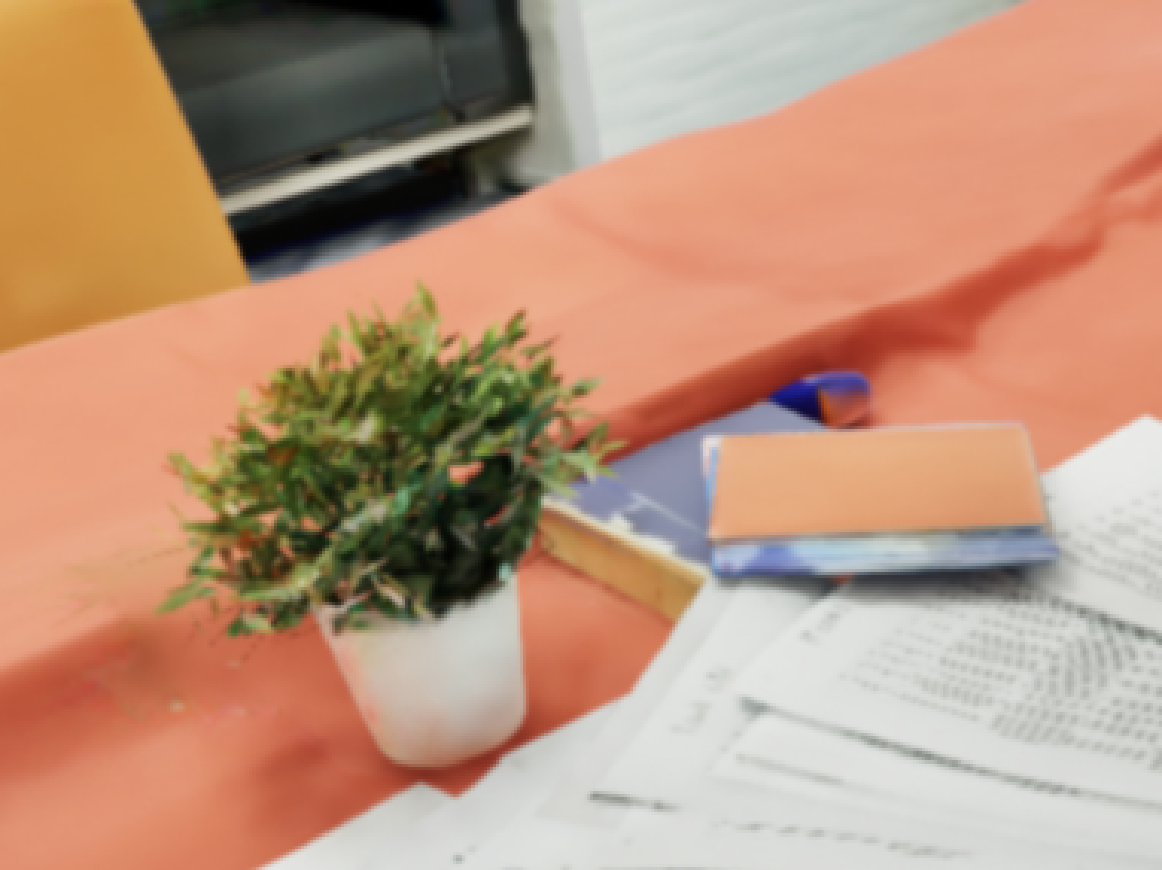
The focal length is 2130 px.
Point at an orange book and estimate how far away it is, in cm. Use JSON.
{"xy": [904, 497], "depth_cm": 125.1}
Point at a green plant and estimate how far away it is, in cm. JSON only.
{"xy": [439, 609], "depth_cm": 107.1}
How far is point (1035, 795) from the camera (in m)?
1.029
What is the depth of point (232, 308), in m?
1.785
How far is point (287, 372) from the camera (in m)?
1.032
